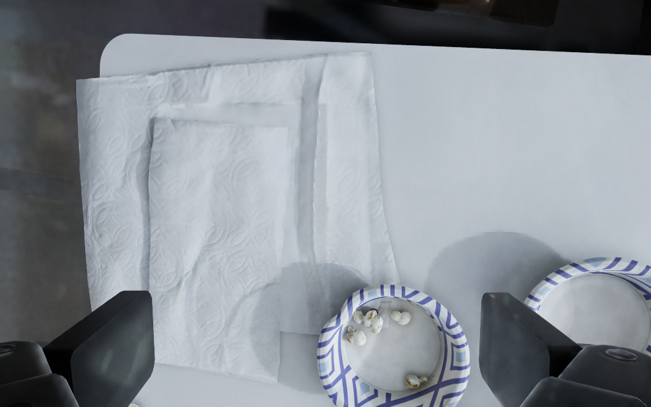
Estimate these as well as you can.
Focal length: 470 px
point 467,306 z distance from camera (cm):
48.0
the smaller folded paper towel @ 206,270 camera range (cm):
52.4
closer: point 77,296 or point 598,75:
point 598,75
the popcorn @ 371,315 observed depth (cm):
48.1
